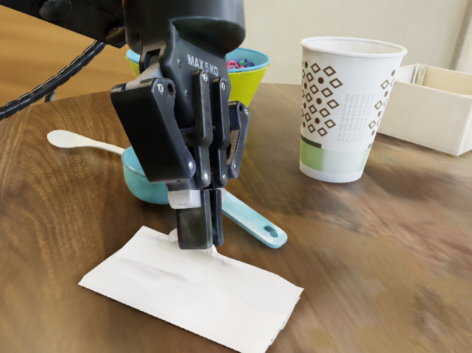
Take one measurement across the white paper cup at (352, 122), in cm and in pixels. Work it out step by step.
Real span ≈ 13.3 cm
Endpoints: (352, 180), (353, 37)
Span in the image = √((353 - 352)² + (180 - 37)²) = 143 px
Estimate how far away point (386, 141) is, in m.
0.544
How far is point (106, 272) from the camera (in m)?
0.293
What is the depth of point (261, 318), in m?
0.263
